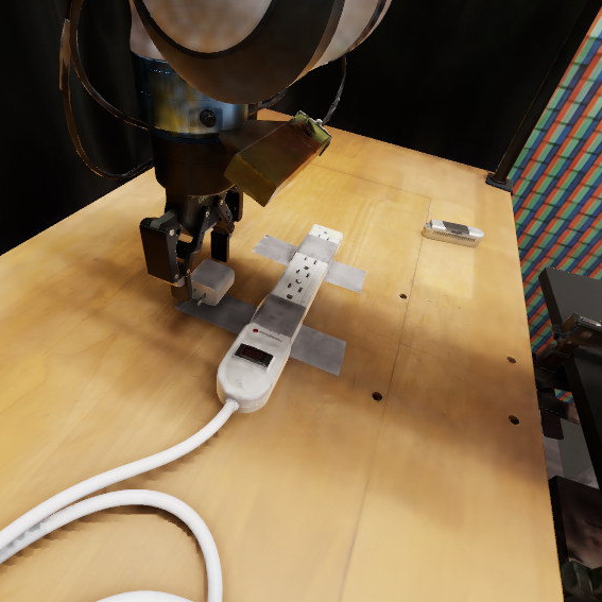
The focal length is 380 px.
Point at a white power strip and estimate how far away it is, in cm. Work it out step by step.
Pixel: (240, 387)
Opposite edges: (224, 356), (275, 382)
Size in the image = √((275 - 224)² + (382 - 356)²) = 57 px
True size ≈ 5.1 cm
Distance from the camera = focal length × true size / size in the image = 380 × 5.1 / 57 = 34.0 cm
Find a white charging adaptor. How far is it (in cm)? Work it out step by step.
Pixel: (217, 277)
Opposite edges: (195, 299), (223, 264)
Size in the image = √((223 - 195)² + (299 - 264)²) = 45 px
True size ≈ 5.1 cm
Distance from the camera = focal length × true size / size in the image = 380 × 5.1 / 45 = 43.1 cm
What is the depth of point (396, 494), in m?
0.297
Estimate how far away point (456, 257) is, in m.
0.553
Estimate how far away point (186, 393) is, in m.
0.339
